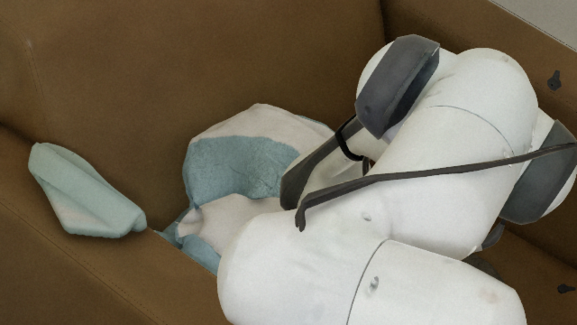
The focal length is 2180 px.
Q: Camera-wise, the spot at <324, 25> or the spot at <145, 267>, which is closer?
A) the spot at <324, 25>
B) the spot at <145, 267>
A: B) the spot at <145, 267>
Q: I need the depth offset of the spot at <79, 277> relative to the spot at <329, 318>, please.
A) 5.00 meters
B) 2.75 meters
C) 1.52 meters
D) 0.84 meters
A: D) 0.84 meters
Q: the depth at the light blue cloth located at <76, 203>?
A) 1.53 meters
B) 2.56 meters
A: B) 2.56 meters
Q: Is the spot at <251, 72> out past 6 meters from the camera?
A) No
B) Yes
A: A) No
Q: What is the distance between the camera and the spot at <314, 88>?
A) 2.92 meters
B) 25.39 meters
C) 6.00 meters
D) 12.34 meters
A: A) 2.92 meters
